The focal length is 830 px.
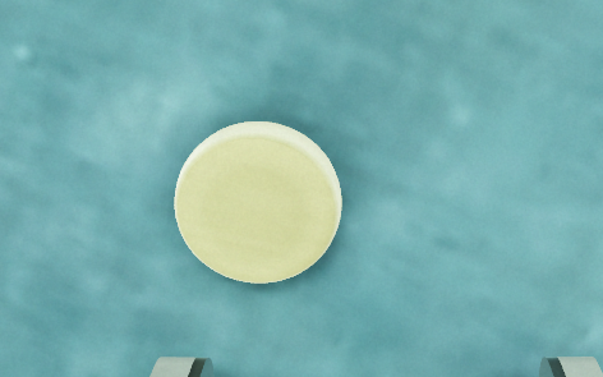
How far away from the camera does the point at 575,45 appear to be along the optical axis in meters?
0.127

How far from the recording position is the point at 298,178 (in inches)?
5.07

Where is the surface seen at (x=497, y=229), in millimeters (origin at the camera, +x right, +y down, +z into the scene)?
(33, 7, 140)

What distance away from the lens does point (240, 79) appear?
13.4 centimetres

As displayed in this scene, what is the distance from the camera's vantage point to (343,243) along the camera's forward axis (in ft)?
0.471

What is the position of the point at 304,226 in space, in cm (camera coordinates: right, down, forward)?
(0.1, 0.6, 13.2)

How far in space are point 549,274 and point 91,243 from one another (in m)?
0.079

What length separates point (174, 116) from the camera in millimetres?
137

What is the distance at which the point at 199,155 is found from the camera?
0.130m

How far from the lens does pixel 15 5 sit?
132 mm

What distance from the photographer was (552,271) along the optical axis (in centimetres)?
14.3

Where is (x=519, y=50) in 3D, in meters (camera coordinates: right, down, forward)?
(0.034, -0.022, 0.128)

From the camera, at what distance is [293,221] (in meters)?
0.132
